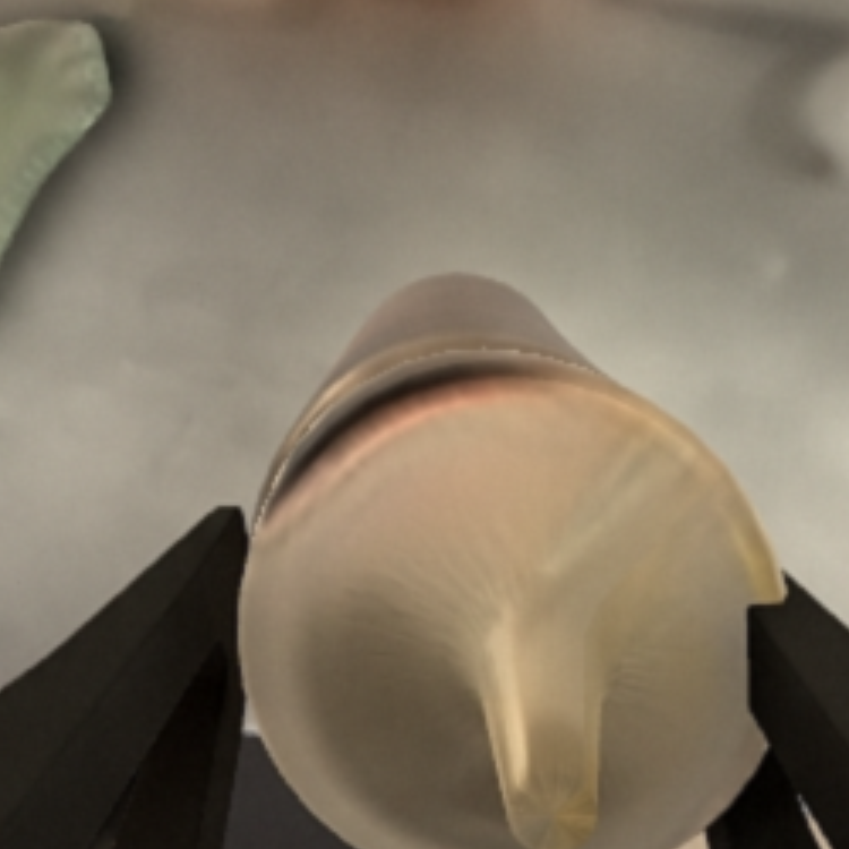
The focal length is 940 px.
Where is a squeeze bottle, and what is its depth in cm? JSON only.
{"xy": [429, 609], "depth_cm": 7.8}
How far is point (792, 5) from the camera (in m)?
0.327
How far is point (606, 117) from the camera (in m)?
0.333
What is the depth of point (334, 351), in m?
0.345
